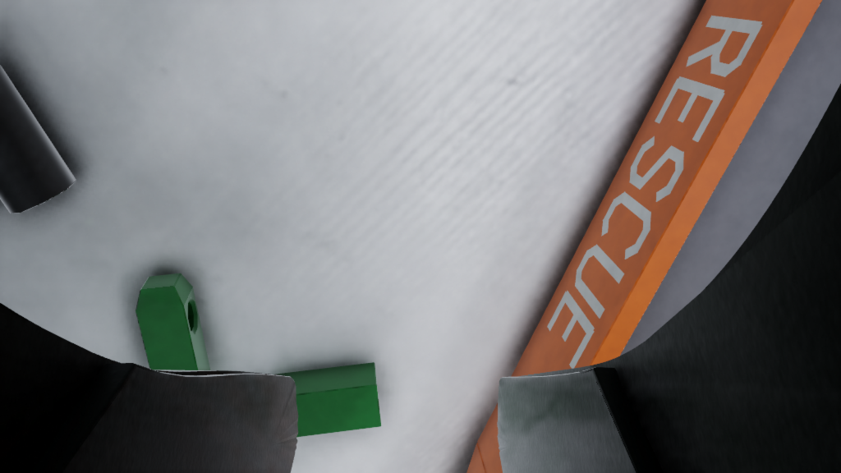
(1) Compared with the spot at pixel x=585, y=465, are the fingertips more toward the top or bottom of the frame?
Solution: top
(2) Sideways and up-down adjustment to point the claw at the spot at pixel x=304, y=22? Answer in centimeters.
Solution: left: 2.3, up: 3.9
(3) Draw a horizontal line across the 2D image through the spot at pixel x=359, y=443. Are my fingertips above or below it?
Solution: above
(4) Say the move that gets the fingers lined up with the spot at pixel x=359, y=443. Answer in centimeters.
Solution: left: 1.4, down: 8.2
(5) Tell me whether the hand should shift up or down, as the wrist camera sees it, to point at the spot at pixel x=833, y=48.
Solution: up
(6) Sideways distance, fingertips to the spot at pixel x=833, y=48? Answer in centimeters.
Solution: right: 10.7
